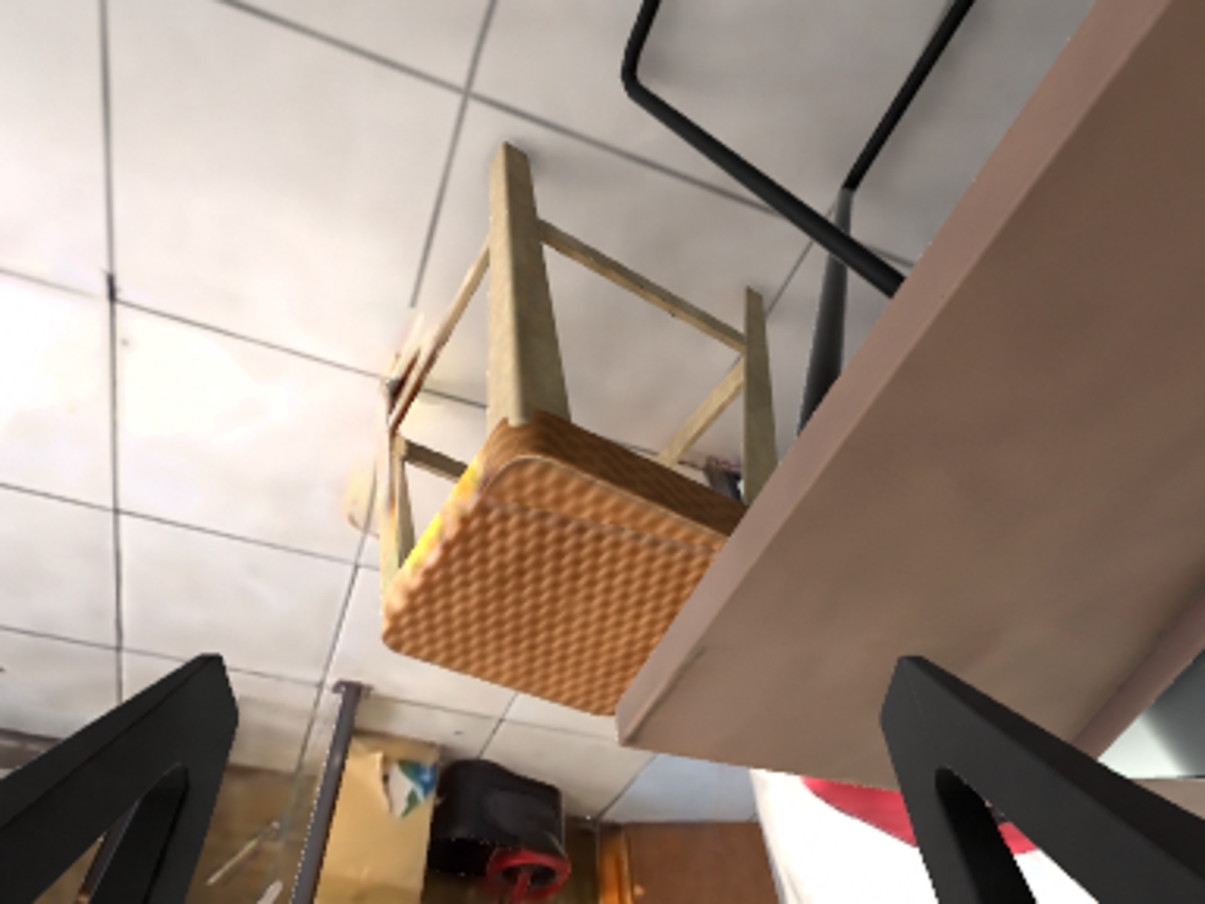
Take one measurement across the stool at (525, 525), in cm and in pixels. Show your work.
Physical size ≈ 45.0 cm
Endpoints: (451, 671), (650, 283)
Size in the image = √((650 - 451)² + (671 - 283)²) = 436 px
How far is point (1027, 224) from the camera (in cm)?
12.9
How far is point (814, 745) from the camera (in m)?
0.247
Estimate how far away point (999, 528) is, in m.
0.179
